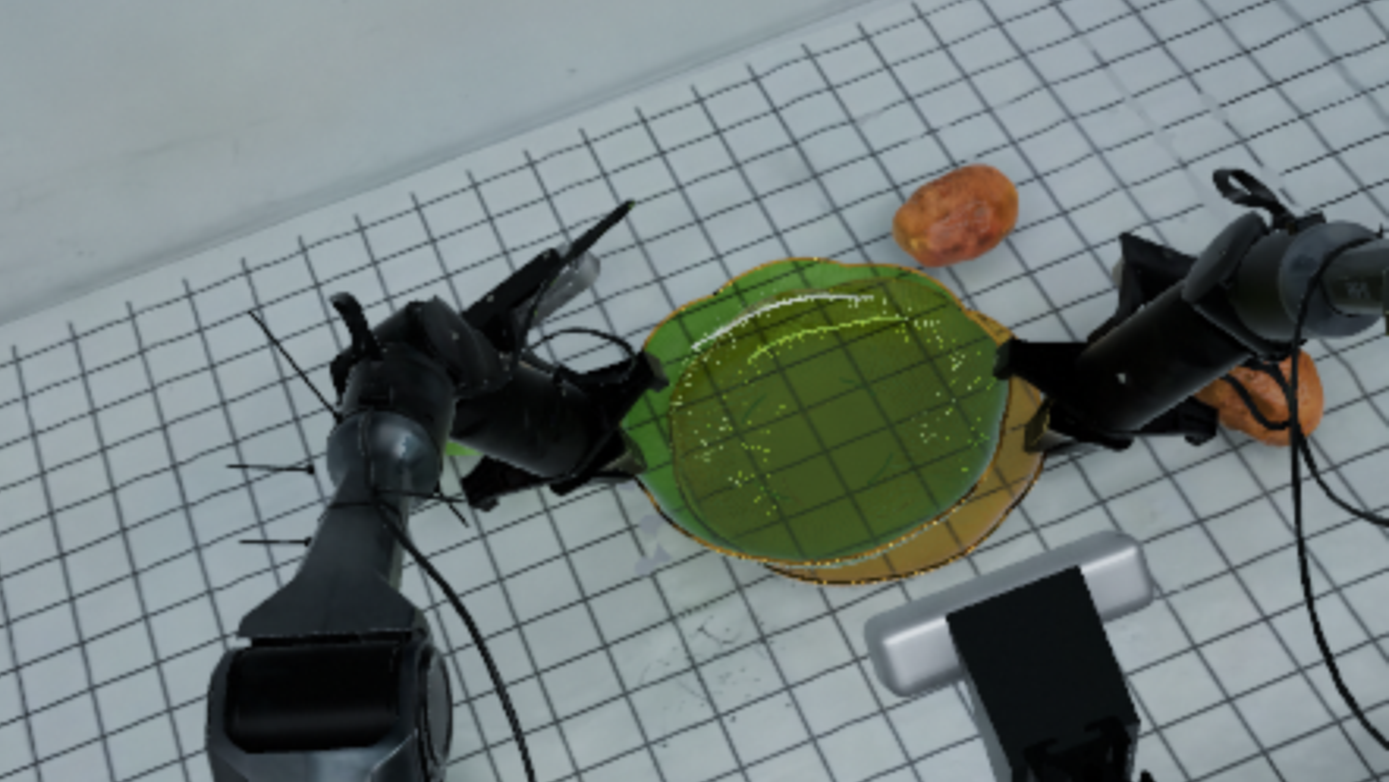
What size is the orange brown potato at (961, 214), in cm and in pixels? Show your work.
True span ≈ 9.0 cm
Edge pixels: (898, 246), (1014, 188)
Apparent span = √((1014 − 898)² + (246 − 188)²) = 130 px
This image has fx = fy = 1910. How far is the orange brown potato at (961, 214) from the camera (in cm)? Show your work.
Depth = focal length × true span ÷ apparent span = 1910 × 9.0 ÷ 130 = 132.2 cm
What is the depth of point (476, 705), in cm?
123.0
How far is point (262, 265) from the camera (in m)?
1.478
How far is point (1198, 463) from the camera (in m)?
1.236
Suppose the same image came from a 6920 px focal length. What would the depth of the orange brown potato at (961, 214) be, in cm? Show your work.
Depth = focal length × true span ÷ apparent span = 6920 × 9.0 ÷ 130 = 479.1 cm
